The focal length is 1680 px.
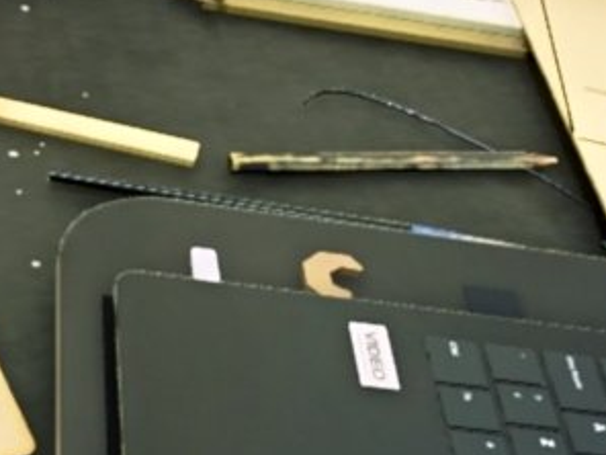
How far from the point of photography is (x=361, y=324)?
501 mm

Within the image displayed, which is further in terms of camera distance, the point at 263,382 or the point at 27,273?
the point at 27,273

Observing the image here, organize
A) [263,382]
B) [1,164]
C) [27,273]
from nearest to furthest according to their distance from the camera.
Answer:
[263,382]
[27,273]
[1,164]

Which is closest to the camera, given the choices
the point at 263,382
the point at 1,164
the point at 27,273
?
the point at 263,382

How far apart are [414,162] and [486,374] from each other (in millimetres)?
142

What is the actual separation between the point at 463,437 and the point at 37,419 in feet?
0.40

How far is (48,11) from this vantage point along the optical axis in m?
0.66

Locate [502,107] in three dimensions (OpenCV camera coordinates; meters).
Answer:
(0.080, -0.048, 0.684)

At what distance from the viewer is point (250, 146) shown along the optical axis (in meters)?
0.61

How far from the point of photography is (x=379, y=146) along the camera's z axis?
637mm

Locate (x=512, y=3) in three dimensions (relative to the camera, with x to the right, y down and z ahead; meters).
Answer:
(0.089, -0.096, 0.731)

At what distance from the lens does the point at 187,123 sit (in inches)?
24.26

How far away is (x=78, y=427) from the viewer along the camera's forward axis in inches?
17.66

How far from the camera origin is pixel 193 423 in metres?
0.45

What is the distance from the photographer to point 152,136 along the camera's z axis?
1.960 ft

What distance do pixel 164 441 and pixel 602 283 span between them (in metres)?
0.19

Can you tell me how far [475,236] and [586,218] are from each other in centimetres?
5.2

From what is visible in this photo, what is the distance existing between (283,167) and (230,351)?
0.14 m

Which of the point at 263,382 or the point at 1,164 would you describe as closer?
the point at 263,382

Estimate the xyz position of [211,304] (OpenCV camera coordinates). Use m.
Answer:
(-0.027, 0.023, 0.492)

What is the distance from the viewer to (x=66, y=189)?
56.5 centimetres

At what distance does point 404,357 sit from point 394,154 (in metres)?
0.14
